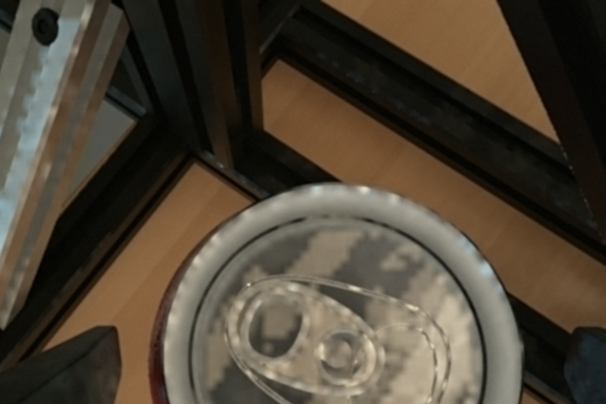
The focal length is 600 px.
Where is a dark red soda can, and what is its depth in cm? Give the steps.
Location: (305, 321)
Endpoints: (147, 365), (523, 365)
Size in pixels = 523 - 147 = 376 px
Real size ≈ 5.9 cm
Depth = focal length * real size / size in pixels = 600 * 5.9 / 376 = 9.4 cm
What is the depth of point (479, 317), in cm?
9.5
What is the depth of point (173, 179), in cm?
22.2
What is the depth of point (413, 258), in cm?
9.6
